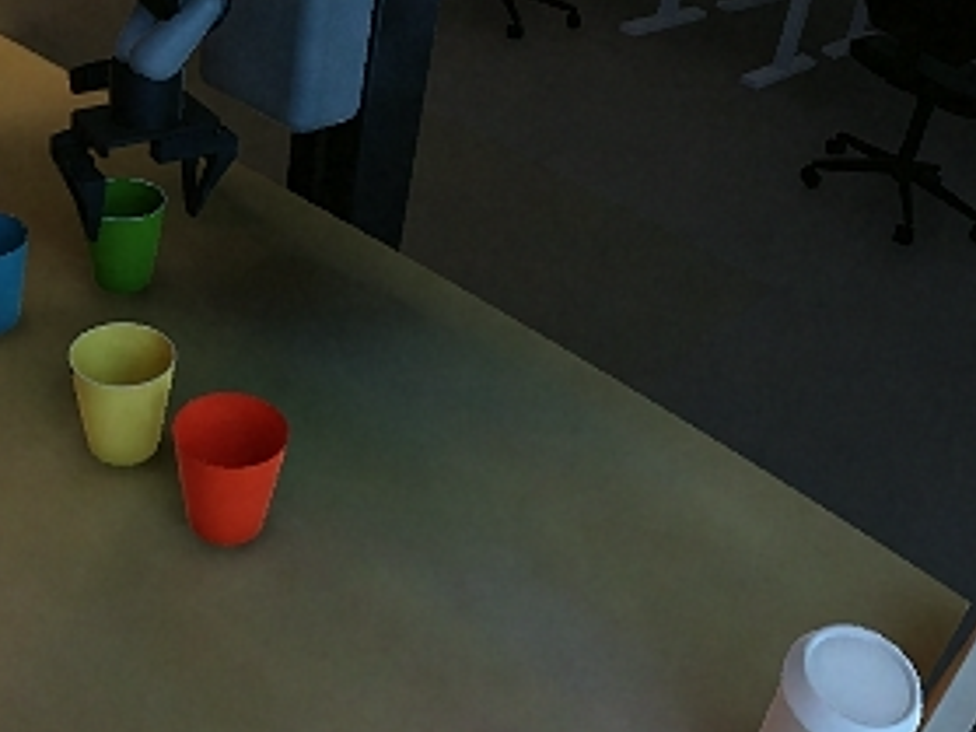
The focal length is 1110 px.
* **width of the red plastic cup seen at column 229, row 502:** 3 inches
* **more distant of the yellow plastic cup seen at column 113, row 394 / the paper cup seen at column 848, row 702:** the yellow plastic cup
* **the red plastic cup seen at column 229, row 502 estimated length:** 4 inches
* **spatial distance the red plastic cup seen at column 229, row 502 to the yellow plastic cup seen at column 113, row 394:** 5 inches
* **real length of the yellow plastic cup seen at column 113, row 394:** 4 inches
